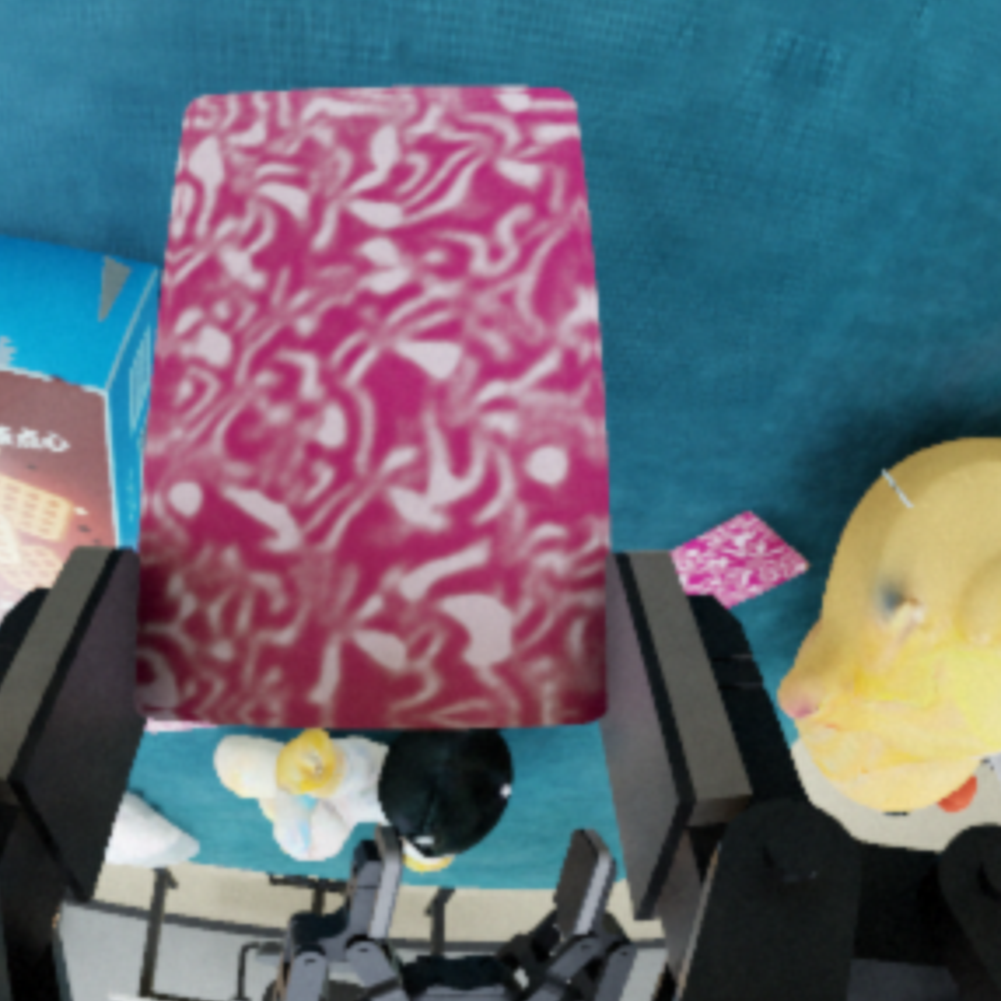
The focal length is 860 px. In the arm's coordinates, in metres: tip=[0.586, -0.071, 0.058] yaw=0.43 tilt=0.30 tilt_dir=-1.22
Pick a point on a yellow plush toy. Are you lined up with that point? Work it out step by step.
Yellow plush toy: at (939, 610)
Going straight down, the gripper lands at: (417, 97)
Gap right in the picture ≈ 0.149 m
Gap up in the picture ≈ -0.099 m
Picture right, in the arm's axes = (cos(yaw), sin(yaw)) = (cos(0.43), sin(0.43)) = (0.909, 0.417)
Picture up, in the arm's axes = (-sin(yaw), cos(yaw)) = (-0.417, 0.909)
Move = gap right × picture right + gap up × picture up = 0.149 × (0.909, 0.417) + (-0.099) × (-0.417, 0.909) = (0.177, -0.028) m
Goal = tip + move = (0.586, -0.071) + (0.177, -0.028) = (0.763, -0.099) m
Distance to move = √(0.177² + (-0.028)²) = 0.179 m
Lined up (within 0.02 m)? 0.179 ≥ 0.02, so no
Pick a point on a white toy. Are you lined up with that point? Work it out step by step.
White toy: at (306, 799)
Going straight down, the gripper lands at: (417, 97)
Gap right in the picture ≈ -0.060 m
Gap up in the picture ≈ -0.352 m
Picture right, in the arm's axes = (cos(yaw), sin(yaw)) = (cos(0.43), sin(0.43)) = (0.909, 0.417)
Picture up, in the arm's axes = (-sin(yaw), cos(yaw)) = (-0.417, 0.909)
Move = gap right × picture right + gap up × picture up = -0.060 × (0.909, 0.417) + (-0.352) × (-0.417, 0.909) = (0.092, -0.345) m
Goal = tip + move = (0.586, -0.071) + (0.092, -0.345) = (0.678, -0.416) m
Distance to move = √(0.092² + (-0.345)²) = 0.357 m
Lined up (within 0.02 m)? 0.357 ≥ 0.02, so no
